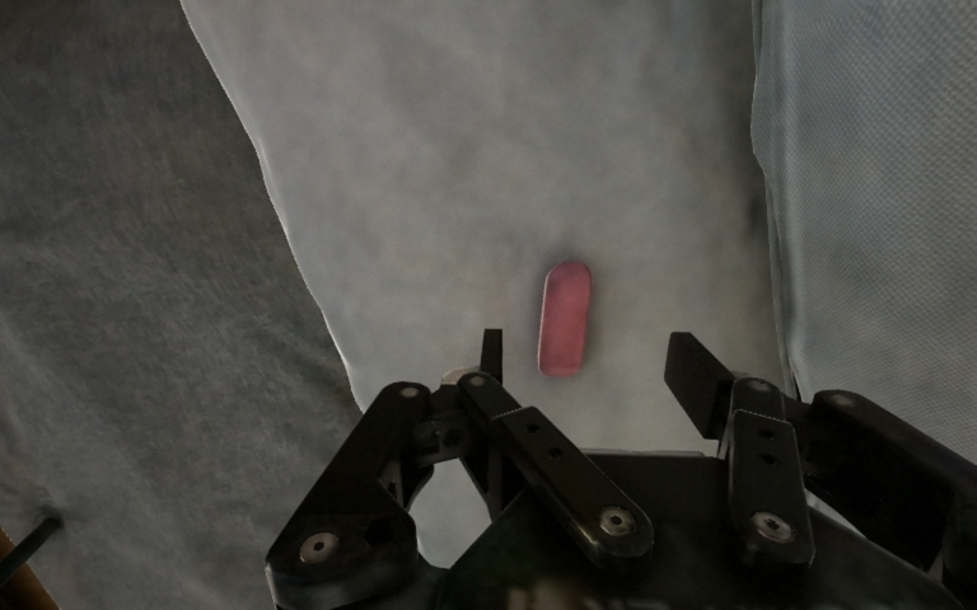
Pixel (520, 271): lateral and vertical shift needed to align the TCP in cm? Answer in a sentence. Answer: The in-plane displacement between the gripper axis and pixel (520, 271) amounts to 2.3 centimetres left and 1.7 centimetres up.
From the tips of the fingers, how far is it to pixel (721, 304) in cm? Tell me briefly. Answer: Distance from the fingertips to pixel (721, 304): 10.0 centimetres.
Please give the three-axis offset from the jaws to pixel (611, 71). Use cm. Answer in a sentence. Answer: To bring the fingertips to pixel (611, 71), the gripper must move 1.4 centimetres right, 10.4 centimetres up and 5.5 centimetres forward.
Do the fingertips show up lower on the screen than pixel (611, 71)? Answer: Yes.
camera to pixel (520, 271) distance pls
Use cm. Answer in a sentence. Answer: Pixel (520, 271) lies at roughly 20.6 centimetres from the camera.
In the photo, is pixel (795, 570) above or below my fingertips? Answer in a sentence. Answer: In the photo, pixel (795, 570) is below the fingertips.
